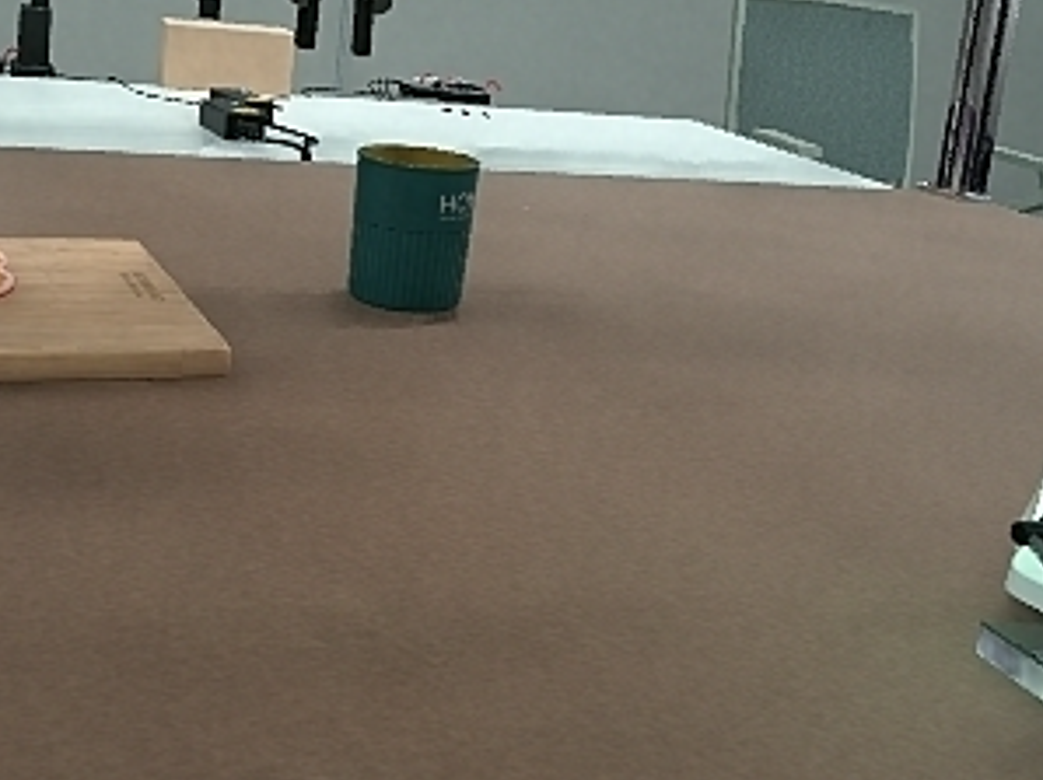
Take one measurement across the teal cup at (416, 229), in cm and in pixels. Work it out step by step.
Physical span ≈ 7.5 cm
Endpoints: (354, 222), (468, 235)
Apparent span = √((468 - 354)² + (235 - 222)²) = 115 px
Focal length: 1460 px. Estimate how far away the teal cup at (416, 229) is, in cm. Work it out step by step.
Distance = focal length · physical span / apparent span = 1460 · 7.5 / 115 = 95.2 cm
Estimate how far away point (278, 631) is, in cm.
51.7
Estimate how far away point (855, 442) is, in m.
0.79
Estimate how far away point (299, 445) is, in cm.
69.7
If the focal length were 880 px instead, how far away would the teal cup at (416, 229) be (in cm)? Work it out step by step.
Distance = focal length · physical span / apparent span = 880 · 7.5 / 115 = 57.4 cm
